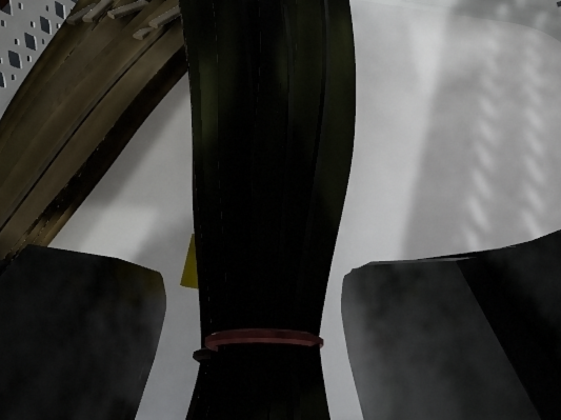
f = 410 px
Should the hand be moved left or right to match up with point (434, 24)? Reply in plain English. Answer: Relative to the gripper, point (434, 24) is on the right.
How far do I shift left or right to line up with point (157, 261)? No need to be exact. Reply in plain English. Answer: The sideways correction needed to align the end effector with point (157, 261) is 3 centimetres to the left.
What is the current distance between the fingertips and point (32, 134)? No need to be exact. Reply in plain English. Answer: The distance from the fingertips to point (32, 134) is 10 centimetres.
